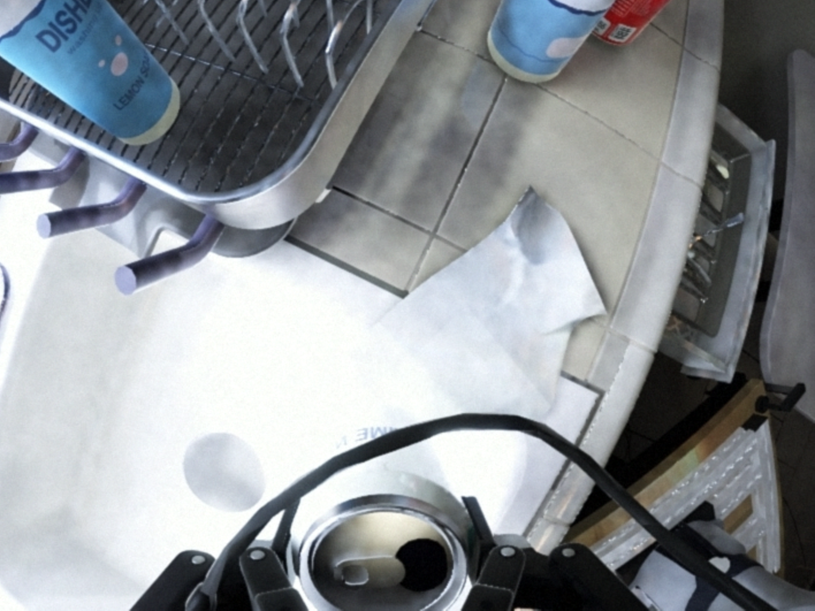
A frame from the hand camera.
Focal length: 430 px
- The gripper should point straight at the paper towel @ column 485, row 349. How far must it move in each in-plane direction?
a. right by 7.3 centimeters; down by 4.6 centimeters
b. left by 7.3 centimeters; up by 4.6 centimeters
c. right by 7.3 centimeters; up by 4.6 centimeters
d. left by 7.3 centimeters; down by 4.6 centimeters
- c. right by 7.3 centimeters; up by 4.6 centimeters
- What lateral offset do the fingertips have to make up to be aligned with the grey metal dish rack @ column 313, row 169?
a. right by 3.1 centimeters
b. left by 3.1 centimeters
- b. left by 3.1 centimeters
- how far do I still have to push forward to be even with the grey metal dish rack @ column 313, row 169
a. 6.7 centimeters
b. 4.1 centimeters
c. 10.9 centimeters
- b. 4.1 centimeters
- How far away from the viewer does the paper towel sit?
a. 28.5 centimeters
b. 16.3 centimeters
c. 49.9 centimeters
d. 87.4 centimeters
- a. 28.5 centimeters
